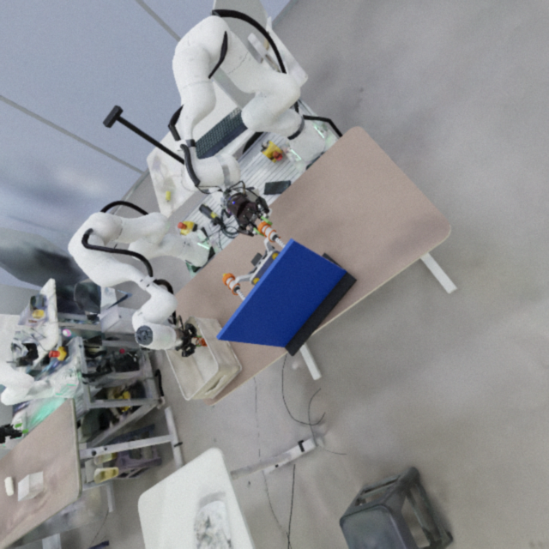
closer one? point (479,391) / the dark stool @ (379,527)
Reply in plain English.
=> Of point (479,391) and the dark stool @ (379,527), the one in front from the camera's view is the dark stool @ (379,527).
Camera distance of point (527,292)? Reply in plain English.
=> The z-distance from the camera to point (527,292) is 1.64 meters.
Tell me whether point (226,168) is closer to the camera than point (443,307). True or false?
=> True.
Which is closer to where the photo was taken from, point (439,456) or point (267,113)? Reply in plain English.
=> Of the two, point (439,456) and point (267,113), the one nearest the camera is point (267,113).
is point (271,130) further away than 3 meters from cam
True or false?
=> False.
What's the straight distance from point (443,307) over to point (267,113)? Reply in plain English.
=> Measured point to point, point (443,307) and point (267,113) are 1.33 meters apart.
